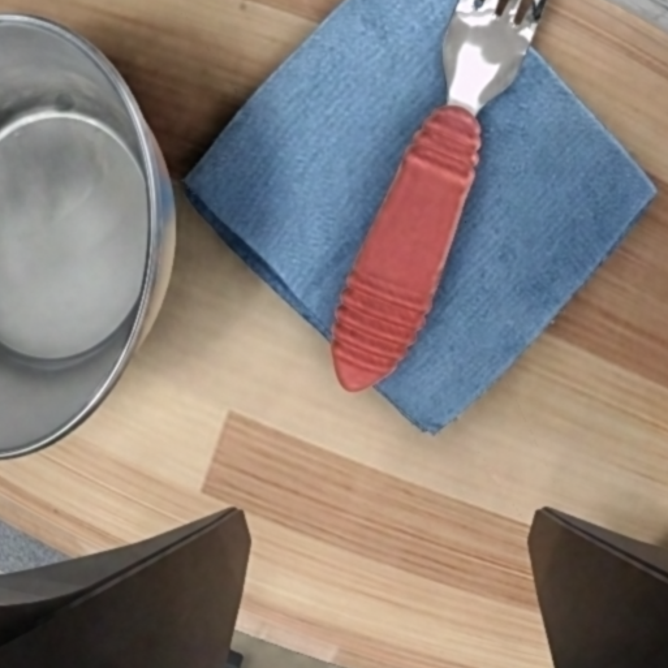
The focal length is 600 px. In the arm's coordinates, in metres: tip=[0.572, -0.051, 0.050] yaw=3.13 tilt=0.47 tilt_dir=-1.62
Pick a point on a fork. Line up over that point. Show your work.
Fork: pixel (490, 60)
Spot straight below the gripper: (384, 427)
Gap right in the image ≈ 0.031 m
Gap up in the image ≈ 0.111 m
Image right, in the arm's axes = (cos(yaw), sin(yaw)) = (cos(3.13), sin(3.13)) = (-1.000, 0.012)
Image up, in the arm's axes = (-sin(yaw), cos(yaw)) = (-0.012, -1.000)
Move = gap right × image right + gap up × image up = 0.031 × (-1.000, 0.012) + 0.111 × (-0.012, -1.000) = (-0.032, -0.111) m
New position = tip + move = (0.572, -0.051) + (-0.032, -0.111) = (0.540, -0.162) m
Length of the move = √((-0.032)² + (-0.111)²) = 0.116 m
Already lined up (within 0.02 m)? 0.116 ≥ 0.02, so no
